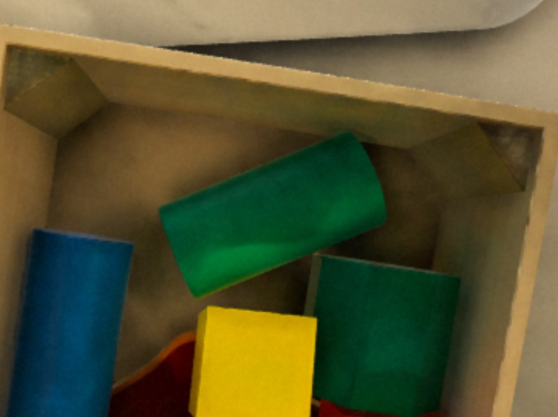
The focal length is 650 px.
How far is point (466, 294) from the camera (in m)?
0.175
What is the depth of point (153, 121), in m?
0.202
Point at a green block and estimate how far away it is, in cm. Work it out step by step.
Position in the image: (356, 315)
Endpoints: (364, 410), (387, 264)
Apparent span = sqrt((387 - 364)**2 + (410 - 264)**2) = 148 px
Physical span ~ 3.8 cm
Distance = focal length * physical span / apparent span = 650 * 3.8 / 148 = 16.7 cm
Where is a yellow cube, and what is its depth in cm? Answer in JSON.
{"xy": [269, 359], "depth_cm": 16.6}
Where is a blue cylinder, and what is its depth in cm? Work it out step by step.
Position in the image: (73, 413)
Endpoints: (17, 333), (118, 349)
Apparent span = sqrt((118 - 17)**2 + (349 - 333)**2) = 102 px
Physical span ~ 2.9 cm
Distance = focal length * physical span / apparent span = 650 * 2.9 / 102 = 18.5 cm
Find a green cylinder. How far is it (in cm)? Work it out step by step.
Position in the image: (215, 235)
Endpoints: (173, 254), (375, 173)
Apparent span = sqrt((375 - 173)**2 + (254 - 173)**2) = 218 px
Physical span ~ 5.9 cm
Distance = focal length * physical span / apparent span = 650 * 5.9 / 218 = 17.6 cm
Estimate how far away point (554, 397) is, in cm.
21.2
